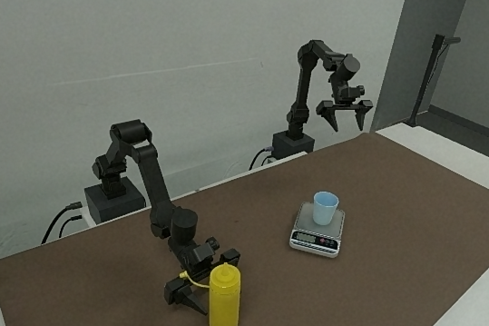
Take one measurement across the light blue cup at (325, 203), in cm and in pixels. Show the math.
True size ≈ 10.5 cm
Endpoints: (324, 225), (326, 191)
Apparent size = sqrt((326 - 324)^2 + (225 - 191)^2) = 34 px
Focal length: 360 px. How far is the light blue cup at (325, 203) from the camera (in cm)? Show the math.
Depth = focal length * true size / apparent size = 360 * 10.5 / 34 = 111.2 cm
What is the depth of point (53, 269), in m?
0.914
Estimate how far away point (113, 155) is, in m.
1.000
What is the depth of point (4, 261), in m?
0.915
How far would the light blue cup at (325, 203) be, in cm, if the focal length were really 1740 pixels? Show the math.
Depth = focal length * true size / apparent size = 1740 * 10.5 / 34 = 537.4 cm
